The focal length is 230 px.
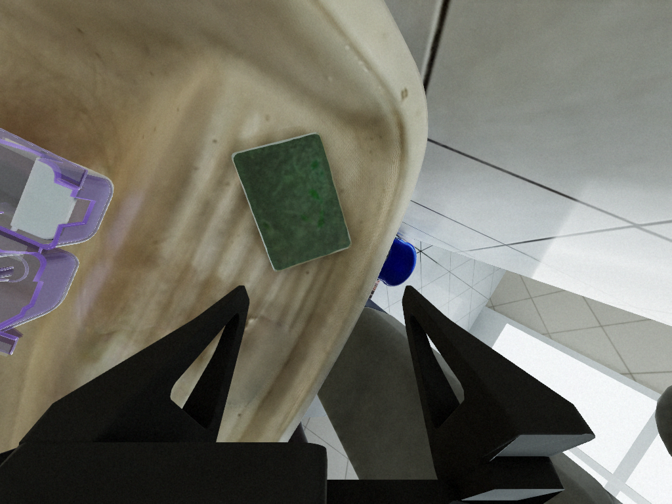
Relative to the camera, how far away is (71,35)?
0.748ft

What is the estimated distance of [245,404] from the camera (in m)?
0.242

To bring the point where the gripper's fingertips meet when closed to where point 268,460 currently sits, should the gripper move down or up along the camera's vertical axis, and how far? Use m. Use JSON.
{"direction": "down", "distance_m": 0.022}

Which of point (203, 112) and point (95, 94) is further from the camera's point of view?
point (95, 94)

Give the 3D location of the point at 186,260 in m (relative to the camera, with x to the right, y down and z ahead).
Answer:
(-0.140, 0.008, 0.214)

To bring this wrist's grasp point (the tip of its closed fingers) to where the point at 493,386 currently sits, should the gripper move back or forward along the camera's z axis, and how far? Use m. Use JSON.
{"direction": "back", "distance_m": 0.068}

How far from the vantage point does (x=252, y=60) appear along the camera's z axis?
7.20 inches

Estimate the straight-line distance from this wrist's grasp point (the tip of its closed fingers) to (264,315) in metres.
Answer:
0.131

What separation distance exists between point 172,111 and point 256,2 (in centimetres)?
13.8

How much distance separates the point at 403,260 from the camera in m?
1.282

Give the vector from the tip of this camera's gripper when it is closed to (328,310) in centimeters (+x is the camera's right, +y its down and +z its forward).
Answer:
(-0.2, 3.9, 11.2)

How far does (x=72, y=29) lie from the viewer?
22.0 centimetres

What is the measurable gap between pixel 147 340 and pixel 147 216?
11.7 cm

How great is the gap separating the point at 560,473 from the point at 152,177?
40.4cm

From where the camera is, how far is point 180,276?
0.215 meters

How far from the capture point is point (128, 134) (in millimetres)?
292

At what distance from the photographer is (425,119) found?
0.196 meters

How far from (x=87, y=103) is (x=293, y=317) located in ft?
1.210

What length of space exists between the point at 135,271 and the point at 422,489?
0.252 m

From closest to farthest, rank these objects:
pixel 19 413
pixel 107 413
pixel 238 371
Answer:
pixel 107 413 → pixel 238 371 → pixel 19 413

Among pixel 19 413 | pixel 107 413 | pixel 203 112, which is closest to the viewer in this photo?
pixel 107 413

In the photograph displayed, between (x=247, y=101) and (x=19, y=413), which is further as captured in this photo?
(x=19, y=413)

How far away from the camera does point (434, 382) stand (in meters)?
0.105

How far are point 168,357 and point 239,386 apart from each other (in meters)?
0.201

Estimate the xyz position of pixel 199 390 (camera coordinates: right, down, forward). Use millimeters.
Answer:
(-62, 63, 103)

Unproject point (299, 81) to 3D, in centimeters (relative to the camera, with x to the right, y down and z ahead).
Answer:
(-3.0, -13.9, 18.5)

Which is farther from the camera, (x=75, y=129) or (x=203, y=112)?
(x=75, y=129)
